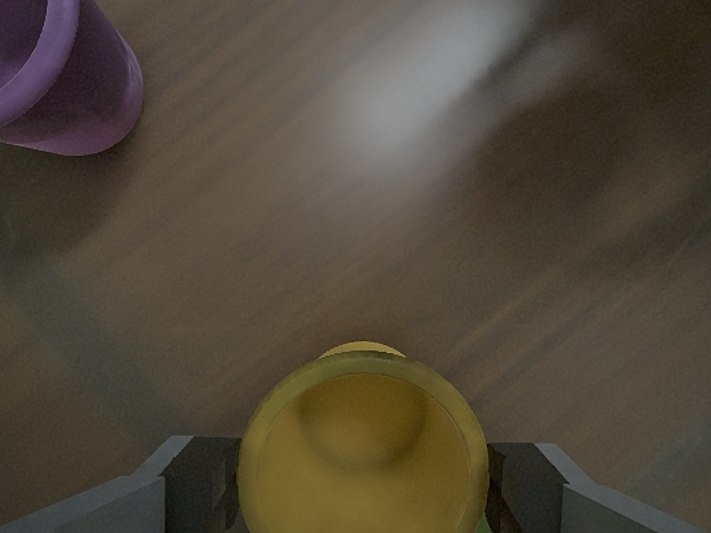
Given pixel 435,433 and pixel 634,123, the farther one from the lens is pixel 634,123.
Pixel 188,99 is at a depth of 13.1 centimeters.
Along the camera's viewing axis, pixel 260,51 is 13.1 centimeters out.
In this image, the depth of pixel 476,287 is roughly 13.4 centimeters.
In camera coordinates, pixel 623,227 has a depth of 13.4 centimeters.
